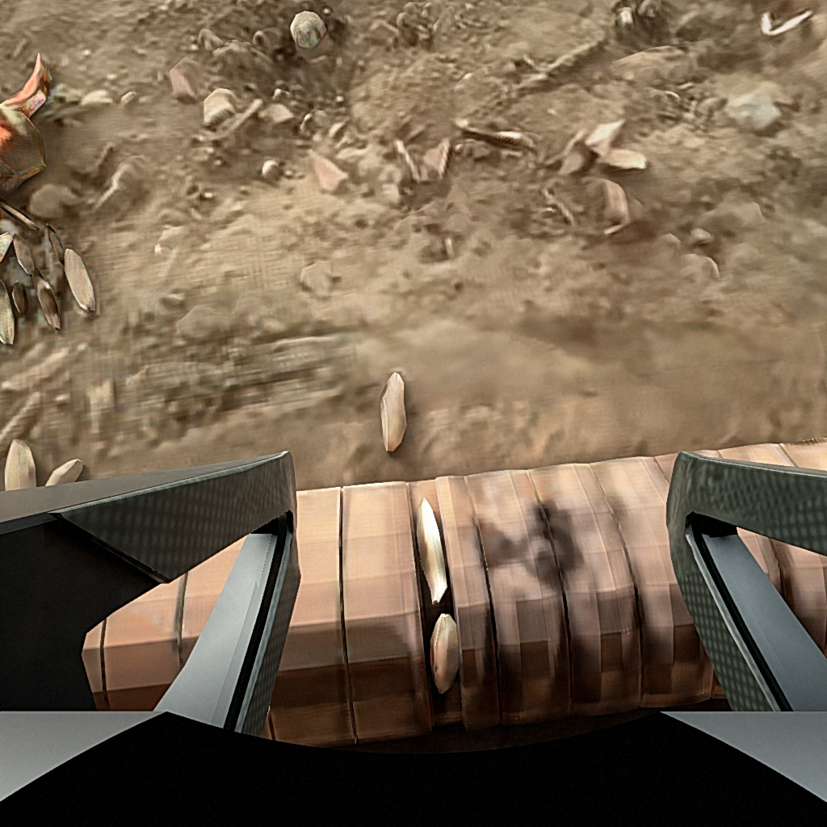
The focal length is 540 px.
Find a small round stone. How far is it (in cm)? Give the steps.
Location: (312, 31)
Edge pixels: (293, 38), (322, 21)
Size in the image = √((322 - 293)² + (38 - 21)²) = 34 px
Physical size ≈ 1.3 cm
Depth = focal length · physical size / size in the image = 540 · 1.3 / 34 = 20.6 cm
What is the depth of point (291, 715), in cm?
14.4
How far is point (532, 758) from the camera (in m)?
0.01
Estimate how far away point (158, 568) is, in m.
0.05
